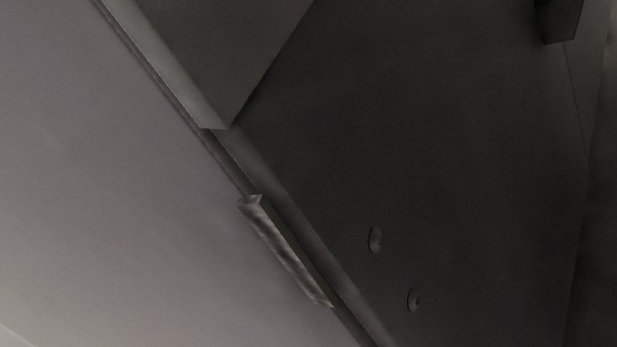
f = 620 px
Find the distance between point (224, 271) and the camera.
A. 66 cm
B. 35 cm
C. 19 cm
D. 123 cm
C. 19 cm
What is the distance between the camera and point (370, 76)?
A. 18 cm
B. 38 cm
A. 18 cm
Which object, point (148, 315) or point (271, 299), has more distance to the camera?
A. point (271, 299)
B. point (148, 315)
B. point (148, 315)
From point (370, 76), how far is point (26, 282)?
A. 20 cm
B. 42 cm
A. 20 cm
How far is point (271, 299) to point (102, 128)?
A. 8 cm
B. 15 cm
A. 8 cm
